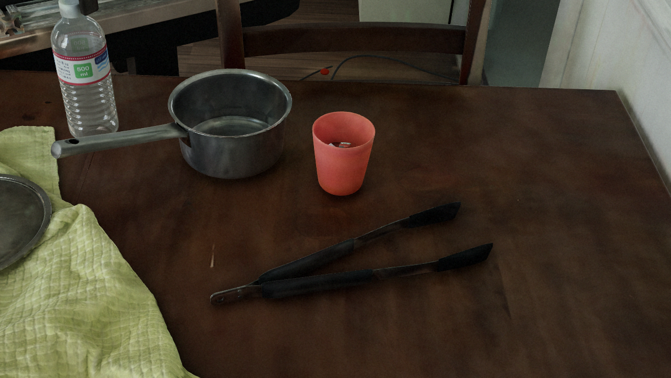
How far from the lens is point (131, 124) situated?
1.087 meters

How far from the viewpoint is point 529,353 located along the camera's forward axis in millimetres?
815

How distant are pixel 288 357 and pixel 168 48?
767mm

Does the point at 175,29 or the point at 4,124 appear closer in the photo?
the point at 4,124

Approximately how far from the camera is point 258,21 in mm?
1461

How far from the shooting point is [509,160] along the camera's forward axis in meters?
1.064

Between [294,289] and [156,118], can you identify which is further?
[156,118]

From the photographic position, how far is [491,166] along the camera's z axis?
1052mm

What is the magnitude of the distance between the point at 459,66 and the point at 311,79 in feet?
1.702

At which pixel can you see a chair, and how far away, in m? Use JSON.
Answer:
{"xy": [304, 41], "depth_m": 1.218}

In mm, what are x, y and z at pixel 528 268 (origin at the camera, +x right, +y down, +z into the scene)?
(222, 91, 909)

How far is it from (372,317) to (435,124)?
374 millimetres

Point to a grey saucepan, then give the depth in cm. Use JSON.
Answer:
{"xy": [231, 133], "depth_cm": 106.8}

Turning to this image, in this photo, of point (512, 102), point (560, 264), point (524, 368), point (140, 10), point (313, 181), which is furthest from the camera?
point (140, 10)

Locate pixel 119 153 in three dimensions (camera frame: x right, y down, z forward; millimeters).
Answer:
(-283, -46, 1036)

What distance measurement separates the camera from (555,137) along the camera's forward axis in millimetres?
1110

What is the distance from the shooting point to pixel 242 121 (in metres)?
1.089

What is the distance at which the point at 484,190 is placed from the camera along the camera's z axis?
1.014m

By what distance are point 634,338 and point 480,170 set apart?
304 mm

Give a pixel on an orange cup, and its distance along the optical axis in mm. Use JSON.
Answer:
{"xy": [335, 169], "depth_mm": 951}

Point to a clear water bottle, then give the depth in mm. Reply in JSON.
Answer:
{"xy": [90, 53], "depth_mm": 958}
